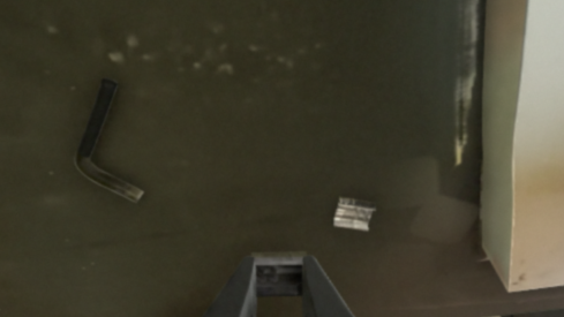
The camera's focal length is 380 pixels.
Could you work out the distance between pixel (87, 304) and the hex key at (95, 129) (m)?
0.107
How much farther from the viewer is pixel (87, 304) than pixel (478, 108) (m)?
0.064
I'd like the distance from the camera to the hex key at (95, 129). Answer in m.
0.143
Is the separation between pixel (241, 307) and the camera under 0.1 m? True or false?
True.
